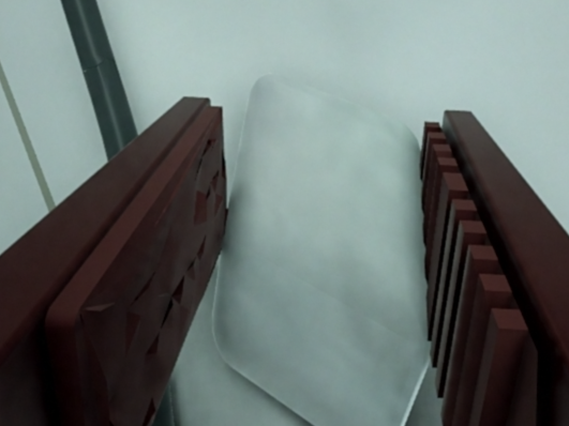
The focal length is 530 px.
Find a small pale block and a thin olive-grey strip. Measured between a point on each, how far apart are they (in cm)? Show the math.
Small pale block: at (329, 350), depth ≈ 6.8 cm
Thin olive-grey strip: at (6, 88), depth ≈ 11.6 cm
Gap across the image ≈ 8.1 cm
Depth gap = 11.6 − 6.8 = 4.8 cm
Straight-line distance = √(gap across the image² + depth gap²) = √(8.1² + 4.8²) = 9.4 cm
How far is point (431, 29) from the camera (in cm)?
12.8
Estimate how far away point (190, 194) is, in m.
0.058
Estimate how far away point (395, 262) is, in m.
0.067
